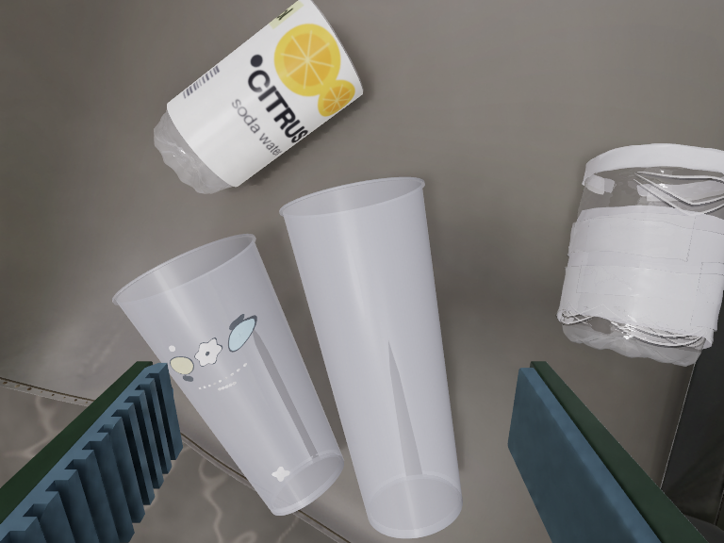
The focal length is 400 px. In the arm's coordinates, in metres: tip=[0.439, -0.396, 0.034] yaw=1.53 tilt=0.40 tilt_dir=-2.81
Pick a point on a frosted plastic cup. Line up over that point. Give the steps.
Frosted plastic cup: pixel (244, 372)
Going straight down, the gripper lands at: (383, 346)
Error right in the image ~ -0.072 m
Error up in the image ~ -0.016 m
Image right, in the arm's axes = (cos(yaw), sin(yaw)) = (cos(1.53), sin(1.53)) = (0.041, 0.999)
Image up, in the arm's axes = (-sin(yaw), cos(yaw)) = (-0.999, 0.041)
Move = error right * image right + error up * image up = -0.072 * (0.041, 0.999) + (-0.016) * (-0.999, 0.041) = (0.013, -0.073) m
New position = tip + move = (0.439, -0.396) + (0.013, -0.073) = (0.452, -0.469) m
Distance to move = sqrt(0.013**2 + (-0.073)**2) = 0.074 m
Lined up already (within 0.02 m)? 0.074 >= 0.02, so no
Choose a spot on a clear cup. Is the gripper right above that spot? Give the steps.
Clear cup: pixel (641, 292)
Going straight down, the gripper lands at: (383, 346)
Error right in the image ~ 0.114 m
Error up in the image ~ 0.025 m
Image right, in the arm's axes = (cos(yaw), sin(yaw)) = (cos(1.53), sin(1.53)) = (0.041, 0.999)
Image up, in the arm's axes = (-sin(yaw), cos(yaw)) = (-0.999, 0.041)
Move = error right * image right + error up * image up = 0.114 * (0.041, 0.999) + 0.025 * (-0.999, 0.041) = (-0.020, 0.115) m
New position = tip + move = (0.439, -0.396) + (-0.020, 0.115) = (0.419, -0.281) m
Distance to move = sqrt((-0.020)**2 + 0.115**2) = 0.117 m
Lined up (within 0.02 m)? 0.117 >= 0.02, so no
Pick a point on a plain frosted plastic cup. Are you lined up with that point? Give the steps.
Plain frosted plastic cup: pixel (412, 458)
Going straight down, the gripper lands at: (383, 346)
Error right in the image ~ 0.012 m
Error up in the image ~ -0.056 m
Image right, in the arm's axes = (cos(yaw), sin(yaw)) = (cos(1.53), sin(1.53)) = (0.041, 0.999)
Image up, in the arm's axes = (-sin(yaw), cos(yaw)) = (-0.999, 0.041)
Move = error right * image right + error up * image up = 0.012 * (0.041, 0.999) + (-0.056) * (-0.999, 0.041) = (0.056, 0.010) m
New position = tip + move = (0.439, -0.396) + (0.056, 0.010) = (0.495, -0.386) m
Distance to move = sqrt(0.056**2 + 0.010**2) = 0.057 m
Lined up (within 0.02 m)? 0.057 >= 0.02, so no
